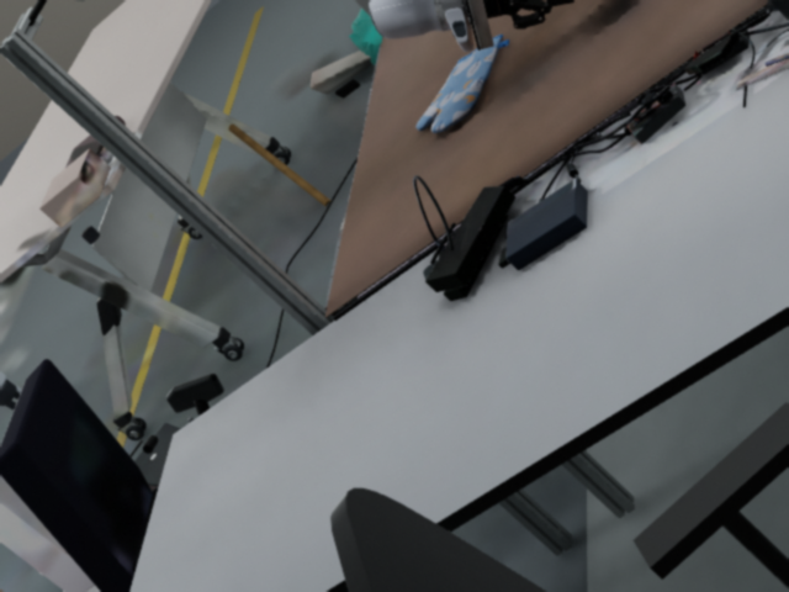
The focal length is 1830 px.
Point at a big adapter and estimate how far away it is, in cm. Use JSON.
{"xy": [480, 239], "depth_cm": 304.6}
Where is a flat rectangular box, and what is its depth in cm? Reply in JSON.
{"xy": [561, 205], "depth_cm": 293.5}
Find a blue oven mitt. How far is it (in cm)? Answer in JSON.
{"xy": [454, 104], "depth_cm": 357.3}
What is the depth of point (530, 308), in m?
2.847
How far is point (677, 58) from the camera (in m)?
3.044
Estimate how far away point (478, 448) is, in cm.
267.0
